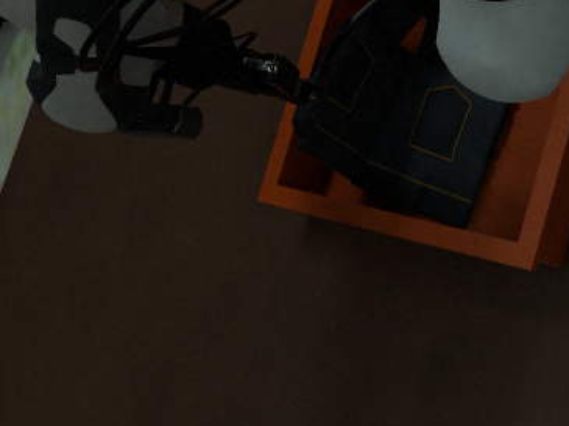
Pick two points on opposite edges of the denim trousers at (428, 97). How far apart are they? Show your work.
Real size ≈ 20.0 cm
Opposite edges: (326, 52), (501, 130)
Size in pixels = √((501 - 326)² + (130 - 52)²) = 192 px
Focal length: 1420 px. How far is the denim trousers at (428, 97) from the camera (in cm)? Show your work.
Distance = focal length · real size / size in pixels = 1420 · 20.0 / 192 = 147.9 cm
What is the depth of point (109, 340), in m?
1.738
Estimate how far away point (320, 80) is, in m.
1.453
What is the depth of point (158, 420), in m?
1.648
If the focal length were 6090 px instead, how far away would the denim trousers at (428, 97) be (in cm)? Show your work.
Distance = focal length · real size / size in pixels = 6090 · 20.0 / 192 = 634.4 cm
